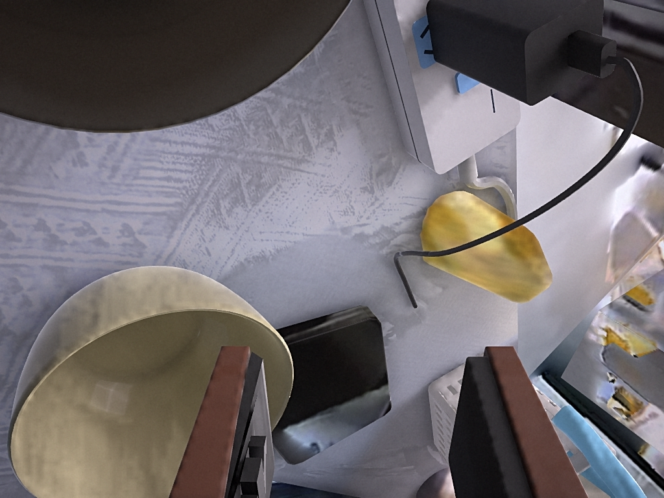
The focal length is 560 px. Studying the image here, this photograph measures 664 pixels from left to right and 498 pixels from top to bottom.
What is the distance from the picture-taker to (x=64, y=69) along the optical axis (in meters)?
0.143

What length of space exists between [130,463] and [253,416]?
0.779 ft

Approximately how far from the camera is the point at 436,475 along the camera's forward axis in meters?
0.550

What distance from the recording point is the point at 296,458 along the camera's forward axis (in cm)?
40.0

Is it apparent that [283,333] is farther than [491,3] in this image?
Yes

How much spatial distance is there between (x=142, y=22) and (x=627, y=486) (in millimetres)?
376

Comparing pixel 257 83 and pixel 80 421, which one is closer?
pixel 257 83

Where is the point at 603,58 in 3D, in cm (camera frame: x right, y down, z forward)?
(9.6, -6.7, 19.8)

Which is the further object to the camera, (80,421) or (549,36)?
(80,421)

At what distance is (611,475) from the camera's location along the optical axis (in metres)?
0.360

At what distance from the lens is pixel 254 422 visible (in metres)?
0.076

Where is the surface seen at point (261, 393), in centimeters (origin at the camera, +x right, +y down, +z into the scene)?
(-1.0, 2.1, 8.2)

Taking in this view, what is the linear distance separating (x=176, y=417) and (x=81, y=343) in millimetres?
114

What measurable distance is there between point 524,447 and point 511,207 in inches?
12.91

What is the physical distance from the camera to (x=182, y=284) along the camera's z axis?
232 mm

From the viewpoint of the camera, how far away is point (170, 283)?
23.1 cm

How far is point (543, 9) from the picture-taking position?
0.208 meters
